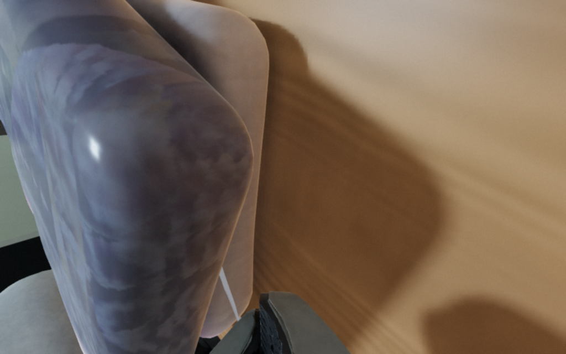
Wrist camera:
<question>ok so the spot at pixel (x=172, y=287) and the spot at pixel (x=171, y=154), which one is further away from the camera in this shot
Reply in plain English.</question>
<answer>Checking the spot at pixel (x=172, y=287) against the spot at pixel (x=171, y=154), the farther from the camera turns out to be the spot at pixel (x=172, y=287).</answer>
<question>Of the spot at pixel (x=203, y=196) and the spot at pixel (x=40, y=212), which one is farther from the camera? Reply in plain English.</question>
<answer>In this photo, of the spot at pixel (x=40, y=212) and the spot at pixel (x=203, y=196), the more distant one is the spot at pixel (x=40, y=212).</answer>
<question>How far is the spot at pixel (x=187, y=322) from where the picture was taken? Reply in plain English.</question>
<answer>The depth of the spot at pixel (x=187, y=322) is 13.9 cm.</answer>
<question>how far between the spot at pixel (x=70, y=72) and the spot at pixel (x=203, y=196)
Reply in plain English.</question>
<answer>The spot at pixel (x=70, y=72) and the spot at pixel (x=203, y=196) sit about 5.4 cm from each other.</answer>
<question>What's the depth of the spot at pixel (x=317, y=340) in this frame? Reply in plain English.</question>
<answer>The camera's distance to the spot at pixel (x=317, y=340) comes out to 7.5 cm.</answer>
